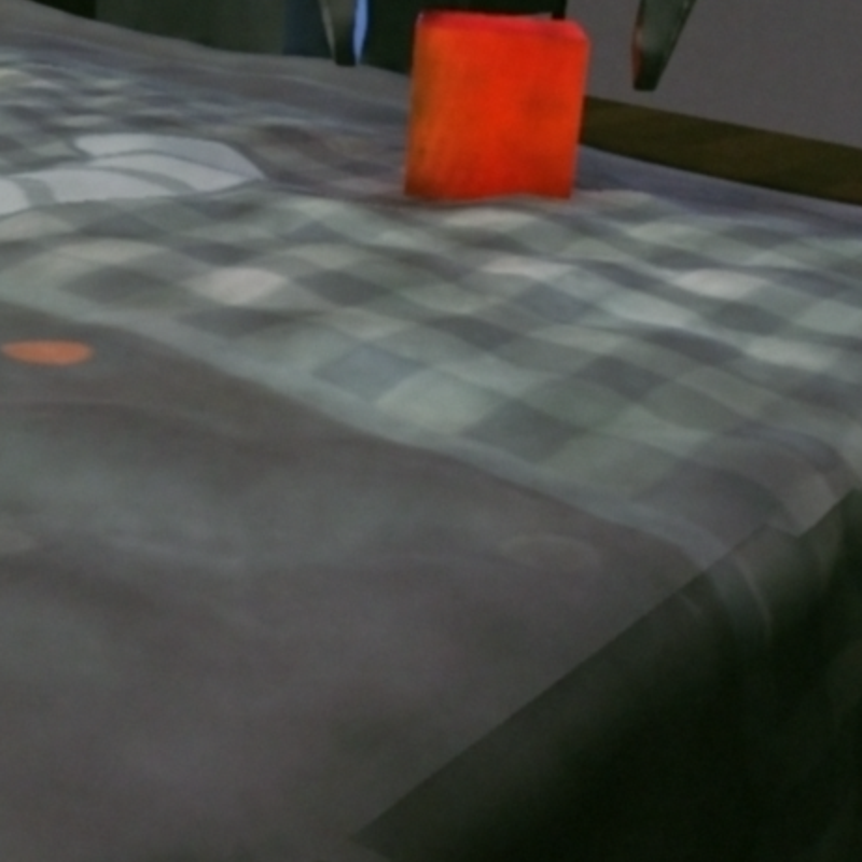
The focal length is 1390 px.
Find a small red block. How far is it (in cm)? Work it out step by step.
Location: (482, 120)
Edge pixels: (410, 102), (580, 116)
Span in pixels = sqrt((580 - 410)^2 + (116 - 102)^2) = 171 px
Physical span ≈ 3.0 cm
Depth = focal length * physical span / span in pixels = 1390 * 3.0 / 171 = 24.4 cm
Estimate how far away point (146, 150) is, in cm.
25.6
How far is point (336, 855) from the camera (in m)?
0.086
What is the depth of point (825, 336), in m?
0.189
